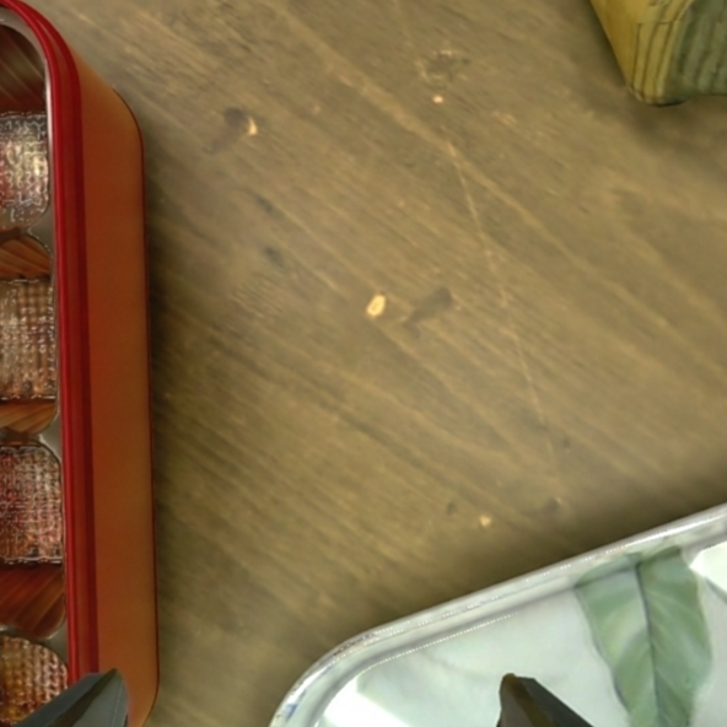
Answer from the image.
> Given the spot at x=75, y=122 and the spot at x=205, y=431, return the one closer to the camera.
the spot at x=75, y=122
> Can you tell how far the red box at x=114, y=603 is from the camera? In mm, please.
about 191 mm
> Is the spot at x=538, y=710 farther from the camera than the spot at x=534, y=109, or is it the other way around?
the spot at x=534, y=109
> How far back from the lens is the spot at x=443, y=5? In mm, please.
about 229 mm
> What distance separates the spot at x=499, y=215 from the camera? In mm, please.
about 230 mm
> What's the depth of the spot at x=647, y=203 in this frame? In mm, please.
about 231 mm
